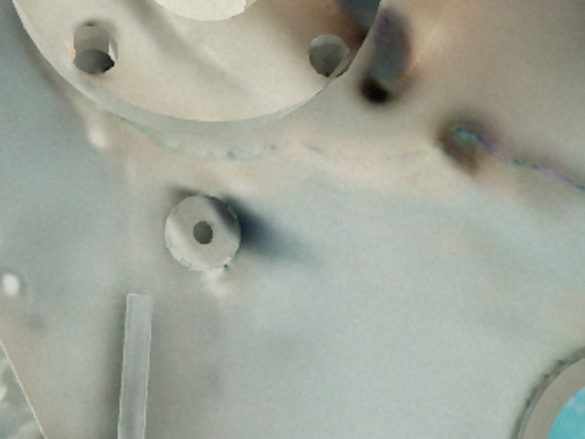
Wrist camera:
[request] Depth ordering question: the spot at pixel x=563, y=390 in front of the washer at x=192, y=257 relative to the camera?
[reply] No
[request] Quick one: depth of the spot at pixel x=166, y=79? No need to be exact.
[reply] 10 cm
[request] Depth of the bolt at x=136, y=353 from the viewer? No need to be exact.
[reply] 10 cm
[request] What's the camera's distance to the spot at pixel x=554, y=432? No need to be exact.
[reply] 15 cm
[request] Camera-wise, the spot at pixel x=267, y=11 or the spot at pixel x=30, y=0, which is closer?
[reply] The spot at pixel x=30, y=0
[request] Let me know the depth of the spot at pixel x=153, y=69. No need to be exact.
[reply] 10 cm
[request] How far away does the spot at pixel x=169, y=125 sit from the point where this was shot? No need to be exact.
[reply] 11 cm
